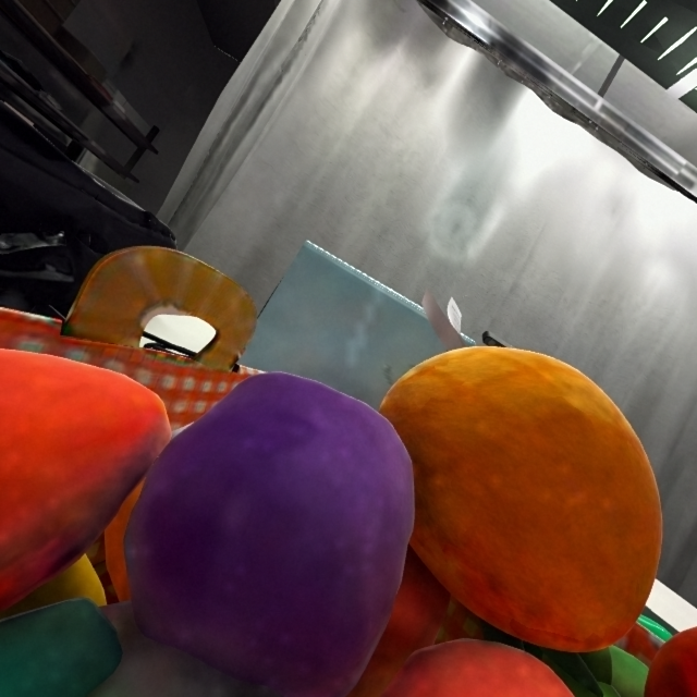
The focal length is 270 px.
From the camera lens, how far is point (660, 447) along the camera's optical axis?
1.345 m

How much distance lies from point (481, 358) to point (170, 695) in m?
0.108

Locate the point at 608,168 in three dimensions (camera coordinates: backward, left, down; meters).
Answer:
(-1.320, -1.252, -0.869)

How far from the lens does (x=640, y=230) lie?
134.5 cm

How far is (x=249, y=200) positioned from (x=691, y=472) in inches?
96.75

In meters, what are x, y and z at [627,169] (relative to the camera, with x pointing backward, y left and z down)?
(-1.335, -1.362, -0.873)

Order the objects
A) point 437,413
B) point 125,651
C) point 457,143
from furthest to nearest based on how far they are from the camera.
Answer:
point 457,143, point 437,413, point 125,651

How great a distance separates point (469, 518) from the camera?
0.074 m

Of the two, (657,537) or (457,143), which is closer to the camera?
(657,537)

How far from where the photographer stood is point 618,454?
0.071 m

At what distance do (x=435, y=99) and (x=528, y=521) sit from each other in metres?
1.704

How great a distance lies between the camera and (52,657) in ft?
0.126

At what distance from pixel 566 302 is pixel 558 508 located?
1.638m

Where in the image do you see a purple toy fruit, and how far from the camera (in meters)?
[269, 485], 0.047 meters

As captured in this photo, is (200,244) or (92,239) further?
(200,244)

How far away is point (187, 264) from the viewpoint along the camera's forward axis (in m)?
0.109

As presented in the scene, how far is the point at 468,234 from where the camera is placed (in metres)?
1.283

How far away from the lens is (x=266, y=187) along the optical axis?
46.30 inches
